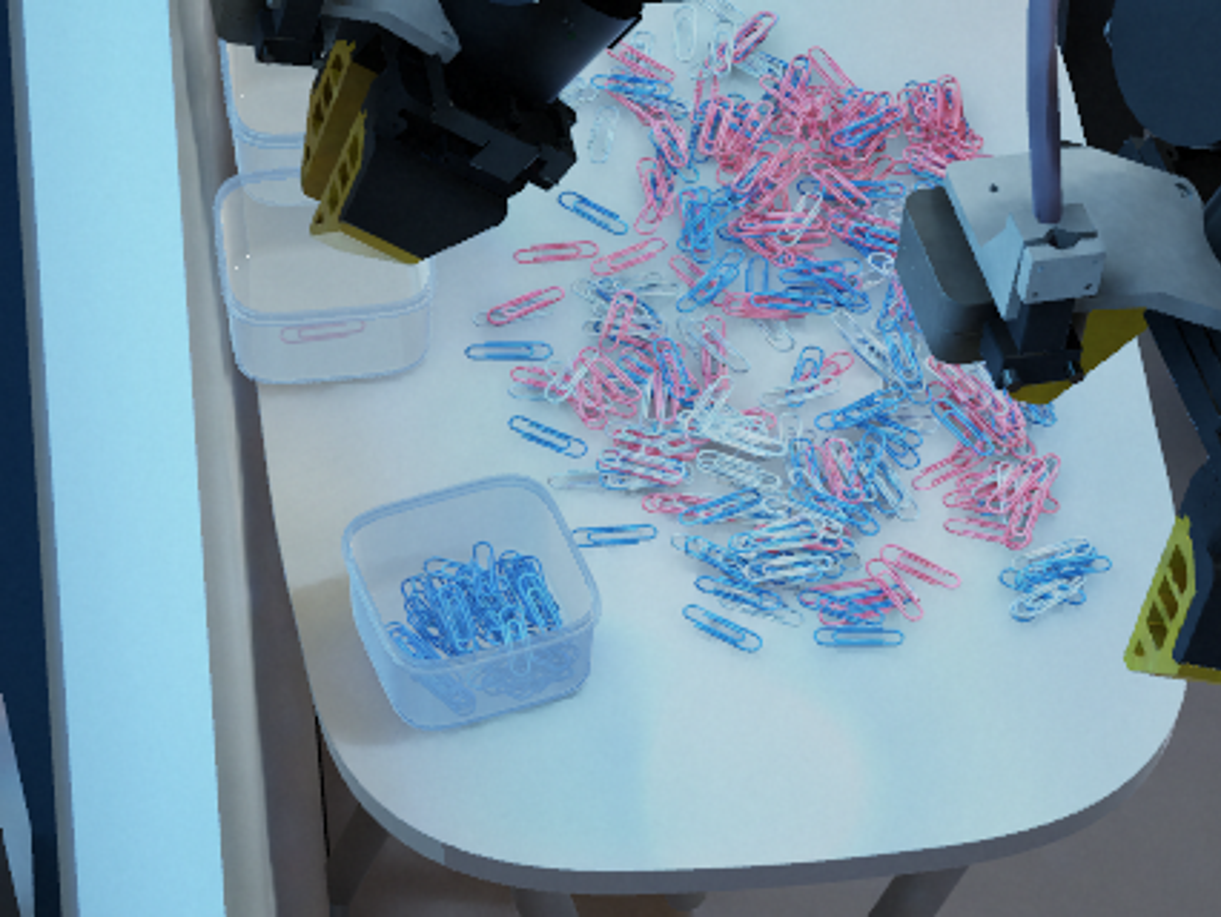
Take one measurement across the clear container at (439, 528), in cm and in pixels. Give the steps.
Actual size ≈ 8.1 cm
Opposite edges: (360, 633), (589, 567)
Size in pixels = sqrt((589 - 360)^2 + (633 - 567)^2) = 238 px
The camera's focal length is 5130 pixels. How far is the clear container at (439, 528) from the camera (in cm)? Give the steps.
Distance = focal length * actual size / size in pixels = 5130 * 8.1 / 238 = 174.6 cm
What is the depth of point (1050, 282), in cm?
124.9
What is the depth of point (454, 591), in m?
1.750
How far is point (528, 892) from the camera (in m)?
1.817
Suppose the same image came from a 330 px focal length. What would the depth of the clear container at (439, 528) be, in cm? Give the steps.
Distance = focal length * actual size / size in pixels = 330 * 8.1 / 238 = 11.2 cm
